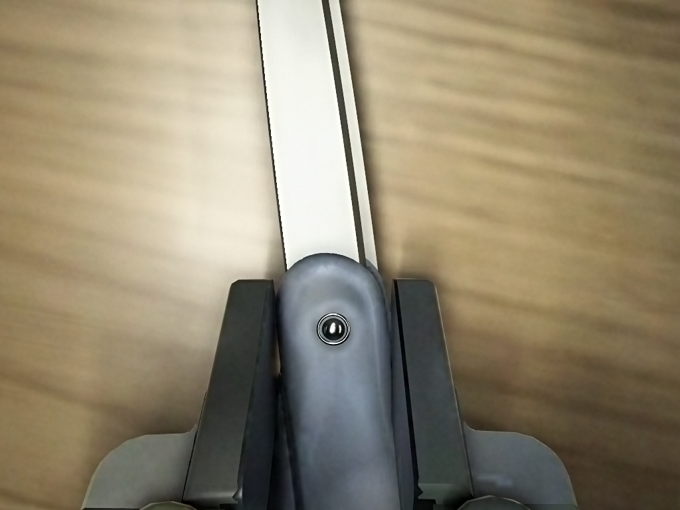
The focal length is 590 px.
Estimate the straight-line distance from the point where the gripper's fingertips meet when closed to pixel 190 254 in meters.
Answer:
0.033

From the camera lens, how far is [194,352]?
118 mm

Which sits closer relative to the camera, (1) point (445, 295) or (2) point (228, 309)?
(2) point (228, 309)

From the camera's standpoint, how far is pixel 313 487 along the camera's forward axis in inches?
3.95

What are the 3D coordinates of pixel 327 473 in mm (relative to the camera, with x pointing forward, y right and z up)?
(100, -2, -37)

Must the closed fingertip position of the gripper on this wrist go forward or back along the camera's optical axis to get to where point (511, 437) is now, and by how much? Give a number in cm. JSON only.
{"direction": "back", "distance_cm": 2.8}

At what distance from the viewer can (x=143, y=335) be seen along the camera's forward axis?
0.117 meters

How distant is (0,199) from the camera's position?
0.112 meters

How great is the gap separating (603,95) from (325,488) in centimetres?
8.7

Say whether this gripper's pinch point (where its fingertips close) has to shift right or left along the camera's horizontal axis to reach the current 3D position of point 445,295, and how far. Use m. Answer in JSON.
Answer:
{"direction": "right", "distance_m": 0.022}

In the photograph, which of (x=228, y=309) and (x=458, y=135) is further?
(x=458, y=135)

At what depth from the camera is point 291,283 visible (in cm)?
9.5

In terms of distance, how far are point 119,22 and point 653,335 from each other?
0.119 metres

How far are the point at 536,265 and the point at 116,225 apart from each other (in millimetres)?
82

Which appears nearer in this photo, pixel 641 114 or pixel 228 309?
pixel 228 309

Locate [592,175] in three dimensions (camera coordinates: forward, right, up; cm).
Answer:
(11.2, 4.8, 1.5)

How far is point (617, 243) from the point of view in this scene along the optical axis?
0.114m

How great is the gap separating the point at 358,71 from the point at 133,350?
0.070m

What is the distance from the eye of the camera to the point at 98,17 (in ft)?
0.349

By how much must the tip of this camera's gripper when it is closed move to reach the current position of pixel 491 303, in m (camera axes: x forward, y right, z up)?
(0.014, 0.031, 0.002)

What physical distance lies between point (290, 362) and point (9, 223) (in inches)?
2.46

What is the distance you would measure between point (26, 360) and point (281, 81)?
0.253 feet

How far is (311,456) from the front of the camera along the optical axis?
99 mm

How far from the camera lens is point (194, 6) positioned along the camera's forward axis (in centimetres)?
10.6

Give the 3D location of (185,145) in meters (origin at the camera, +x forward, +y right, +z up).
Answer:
(0.111, -0.029, 0.021)
